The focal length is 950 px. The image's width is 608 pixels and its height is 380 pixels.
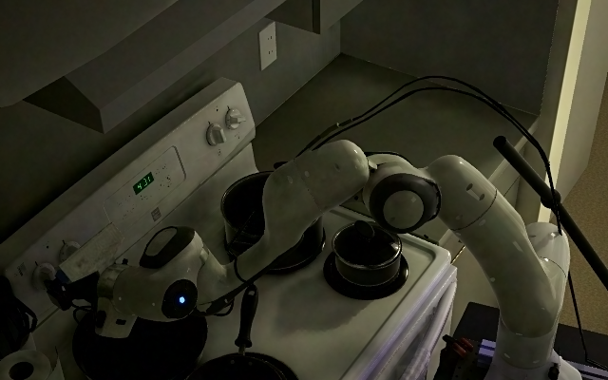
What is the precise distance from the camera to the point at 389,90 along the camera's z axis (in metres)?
2.670

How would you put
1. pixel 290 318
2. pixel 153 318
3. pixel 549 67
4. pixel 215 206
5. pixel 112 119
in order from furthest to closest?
1. pixel 549 67
2. pixel 215 206
3. pixel 290 318
4. pixel 153 318
5. pixel 112 119

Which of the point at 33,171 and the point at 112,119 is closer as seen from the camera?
the point at 112,119

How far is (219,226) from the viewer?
224.3cm

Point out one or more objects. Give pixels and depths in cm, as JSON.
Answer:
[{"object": "small round cookware", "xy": [370, 248], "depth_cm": 204.0}]

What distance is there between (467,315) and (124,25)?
2065 mm

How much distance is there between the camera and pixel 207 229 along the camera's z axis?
7.320 feet

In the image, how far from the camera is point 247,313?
1924mm

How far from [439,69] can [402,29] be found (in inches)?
6.02

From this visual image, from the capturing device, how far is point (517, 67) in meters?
2.514

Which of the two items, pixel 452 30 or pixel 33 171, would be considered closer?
pixel 33 171

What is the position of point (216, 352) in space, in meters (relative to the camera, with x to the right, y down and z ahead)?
(-0.181, 0.335, 1.946)

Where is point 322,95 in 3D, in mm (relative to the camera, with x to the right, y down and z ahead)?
(52, -265, 2659)

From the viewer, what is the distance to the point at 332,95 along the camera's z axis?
8.720ft

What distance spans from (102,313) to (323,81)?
4.127ft

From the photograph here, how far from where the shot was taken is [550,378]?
1843 mm

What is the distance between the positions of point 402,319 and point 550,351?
0.320m

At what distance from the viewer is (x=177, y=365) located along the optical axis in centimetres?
190.1
